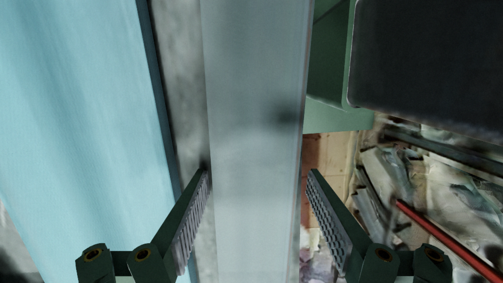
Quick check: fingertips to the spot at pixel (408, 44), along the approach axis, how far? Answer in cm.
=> 3.4 centimeters.
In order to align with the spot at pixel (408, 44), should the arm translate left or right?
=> Right.
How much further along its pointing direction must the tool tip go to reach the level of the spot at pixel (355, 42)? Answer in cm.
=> 11.6 centimeters.
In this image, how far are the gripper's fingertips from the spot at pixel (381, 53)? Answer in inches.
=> 6.6 inches.
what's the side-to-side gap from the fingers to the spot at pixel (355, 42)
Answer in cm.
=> Right 11.9 centimeters.
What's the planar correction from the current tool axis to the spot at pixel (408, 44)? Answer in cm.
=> Right 12.2 centimeters, up 10.2 centimeters.
